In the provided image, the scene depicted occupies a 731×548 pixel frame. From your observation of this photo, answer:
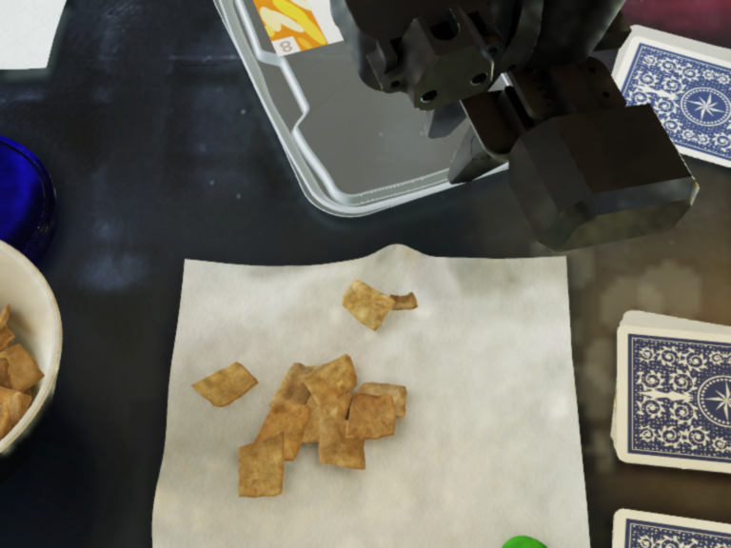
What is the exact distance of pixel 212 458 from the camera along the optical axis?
53.1 centimetres

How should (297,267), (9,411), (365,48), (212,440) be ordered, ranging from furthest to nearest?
(297,267)
(212,440)
(9,411)
(365,48)

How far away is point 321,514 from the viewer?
1.701ft

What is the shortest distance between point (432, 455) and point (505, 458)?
0.029 m

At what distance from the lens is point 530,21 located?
46.5 cm

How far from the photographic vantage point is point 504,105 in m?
0.510

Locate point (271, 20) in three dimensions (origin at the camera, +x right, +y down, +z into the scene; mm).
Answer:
(-46, -124, 658)

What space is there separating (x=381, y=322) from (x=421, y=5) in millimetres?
155

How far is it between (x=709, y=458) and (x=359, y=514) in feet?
0.457

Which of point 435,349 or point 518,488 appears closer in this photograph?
point 518,488

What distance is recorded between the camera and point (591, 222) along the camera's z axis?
0.465 metres

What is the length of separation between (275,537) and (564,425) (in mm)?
123

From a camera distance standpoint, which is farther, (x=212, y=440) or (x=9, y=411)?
(x=212, y=440)

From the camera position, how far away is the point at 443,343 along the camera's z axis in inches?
22.06

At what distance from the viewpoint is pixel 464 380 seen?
55.1 centimetres

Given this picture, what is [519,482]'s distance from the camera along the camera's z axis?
52.5cm

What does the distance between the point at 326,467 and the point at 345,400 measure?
2.9 centimetres

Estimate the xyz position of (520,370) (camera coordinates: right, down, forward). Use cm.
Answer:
(6.3, 3.9, 55.1)

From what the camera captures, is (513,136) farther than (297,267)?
No

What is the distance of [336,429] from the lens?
533mm

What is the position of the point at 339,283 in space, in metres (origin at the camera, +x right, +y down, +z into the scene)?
(-0.011, 0.004, 0.574)

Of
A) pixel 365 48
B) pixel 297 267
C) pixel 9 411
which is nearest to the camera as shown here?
pixel 365 48

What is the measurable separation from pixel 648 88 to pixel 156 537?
310mm
